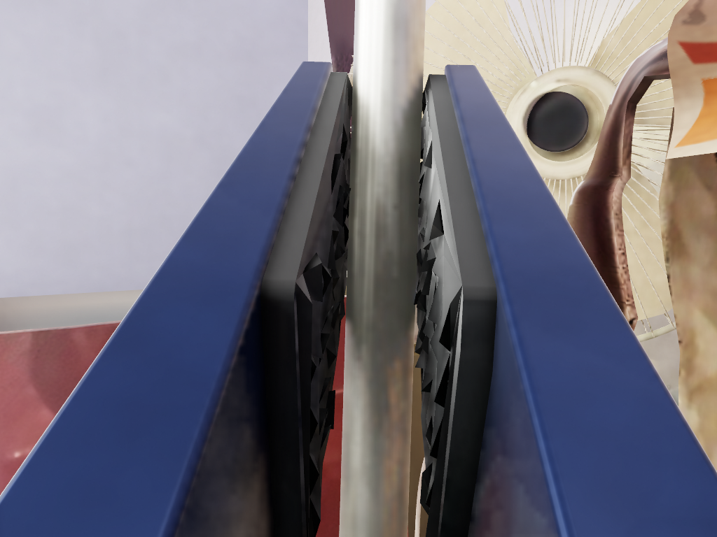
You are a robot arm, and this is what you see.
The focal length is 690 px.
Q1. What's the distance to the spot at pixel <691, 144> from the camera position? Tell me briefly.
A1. It's 30 centimeters away.

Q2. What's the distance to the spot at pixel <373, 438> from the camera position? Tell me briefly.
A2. It's 8 centimeters away.

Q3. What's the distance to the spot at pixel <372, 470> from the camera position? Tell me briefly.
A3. It's 8 centimeters away.

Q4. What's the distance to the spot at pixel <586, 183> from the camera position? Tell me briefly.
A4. It's 35 centimeters away.

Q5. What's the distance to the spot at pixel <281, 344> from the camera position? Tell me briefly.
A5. It's 4 centimeters away.

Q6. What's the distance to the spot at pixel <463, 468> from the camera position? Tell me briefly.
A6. It's 5 centimeters away.

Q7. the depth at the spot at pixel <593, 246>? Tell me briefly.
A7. Somewhere near 35 centimeters.

